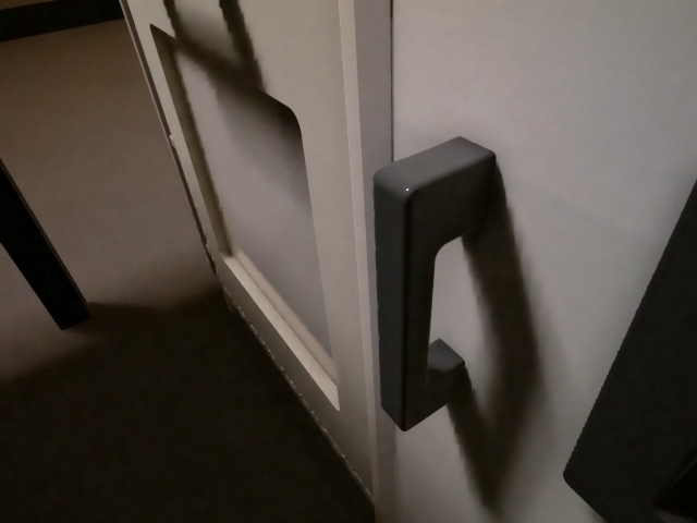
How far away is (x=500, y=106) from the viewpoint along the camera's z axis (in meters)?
0.097

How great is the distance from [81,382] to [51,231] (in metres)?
0.342

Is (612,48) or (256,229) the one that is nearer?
(612,48)

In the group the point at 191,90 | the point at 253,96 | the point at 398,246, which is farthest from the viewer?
the point at 191,90

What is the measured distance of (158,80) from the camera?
37.3 cm

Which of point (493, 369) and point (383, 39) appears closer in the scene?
point (383, 39)

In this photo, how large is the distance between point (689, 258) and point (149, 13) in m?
0.345

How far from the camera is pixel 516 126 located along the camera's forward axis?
9.6 cm

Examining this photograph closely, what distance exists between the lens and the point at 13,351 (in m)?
0.544

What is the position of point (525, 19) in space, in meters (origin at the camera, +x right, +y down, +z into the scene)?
(0.032, -0.044, 0.084)

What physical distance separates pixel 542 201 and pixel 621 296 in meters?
0.024

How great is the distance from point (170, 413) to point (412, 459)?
1.049 ft

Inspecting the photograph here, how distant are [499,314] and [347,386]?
0.548ft

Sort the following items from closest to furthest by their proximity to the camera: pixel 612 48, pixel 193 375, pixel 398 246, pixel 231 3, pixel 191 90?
1. pixel 612 48
2. pixel 398 246
3. pixel 231 3
4. pixel 191 90
5. pixel 193 375

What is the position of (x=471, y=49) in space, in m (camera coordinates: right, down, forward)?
(0.026, -0.044, 0.097)

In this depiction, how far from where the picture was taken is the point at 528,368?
0.124 m

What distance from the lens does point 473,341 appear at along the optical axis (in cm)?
14.2

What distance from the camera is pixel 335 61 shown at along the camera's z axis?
0.474 feet

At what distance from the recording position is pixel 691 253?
0.231 feet

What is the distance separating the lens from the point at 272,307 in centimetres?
40.2

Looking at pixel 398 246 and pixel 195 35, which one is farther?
pixel 195 35

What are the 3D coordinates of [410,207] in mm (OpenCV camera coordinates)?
(13, -11, 96)

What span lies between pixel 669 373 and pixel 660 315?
1.2cm
